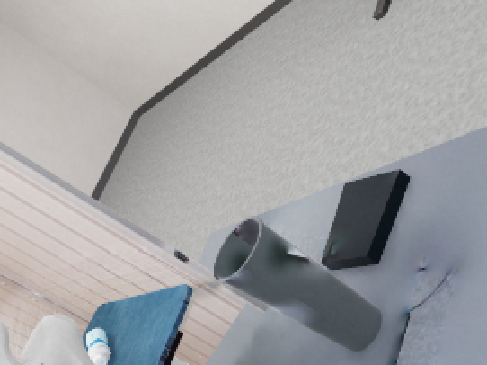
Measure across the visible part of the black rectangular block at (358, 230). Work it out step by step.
True span ≈ 39.5 cm
Edge pixels: (345, 267), (380, 174)
Apparent span = √((380 - 345)² + (267 - 174)²) = 99 px
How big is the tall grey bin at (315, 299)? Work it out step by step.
True span ≈ 59.0 cm
Edge pixels: (224, 241), (380, 324)
Apparent span = √((380 - 224)² + (324 - 241)²) = 177 px
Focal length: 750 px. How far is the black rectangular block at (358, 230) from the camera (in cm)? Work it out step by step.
Distance from the camera = focal length · true span / apparent span = 750 · 39.5 / 99 = 299.2 cm
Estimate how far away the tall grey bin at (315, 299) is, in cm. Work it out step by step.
Distance from the camera = focal length · true span / apparent span = 750 · 59.0 / 177 = 250.0 cm
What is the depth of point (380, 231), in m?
2.728
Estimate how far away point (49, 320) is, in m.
1.624
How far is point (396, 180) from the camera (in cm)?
279.7
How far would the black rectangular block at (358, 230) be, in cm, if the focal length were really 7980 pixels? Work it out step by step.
Distance from the camera = focal length · true span / apparent span = 7980 · 39.5 / 99 = 3183.9 cm
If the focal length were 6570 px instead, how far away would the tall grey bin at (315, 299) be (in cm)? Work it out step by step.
Distance from the camera = focal length · true span / apparent span = 6570 · 59.0 / 177 = 2190.0 cm
